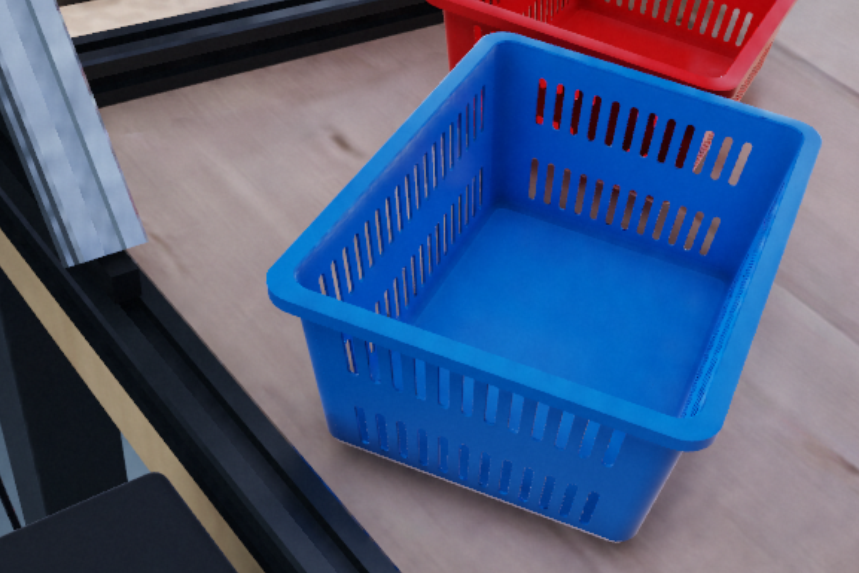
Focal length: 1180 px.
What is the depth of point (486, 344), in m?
0.37
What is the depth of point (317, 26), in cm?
47.7
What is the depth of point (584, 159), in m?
0.41
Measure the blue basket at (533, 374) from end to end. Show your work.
True size: about 11.6 cm
Edges: (332, 200), (750, 347)
Apparent size = sqrt((750 - 332)^2 + (347 - 200)^2) = 443 px
